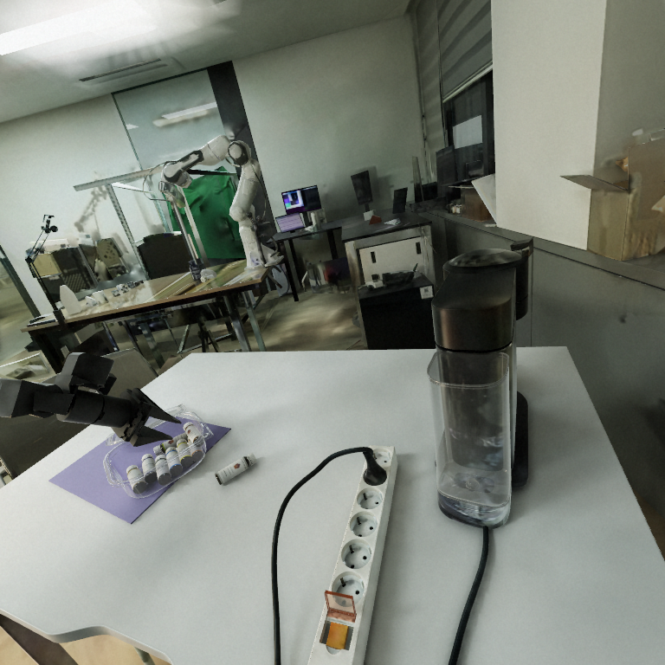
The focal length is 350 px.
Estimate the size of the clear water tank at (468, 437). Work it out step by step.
True size ≈ 20.1 cm
Edge pixels: (467, 354), (470, 503)
Apparent size = √((470 - 467)² + (503 - 354)²) = 149 px
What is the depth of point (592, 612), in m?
0.371
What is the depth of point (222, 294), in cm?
199.7
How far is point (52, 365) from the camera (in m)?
2.165
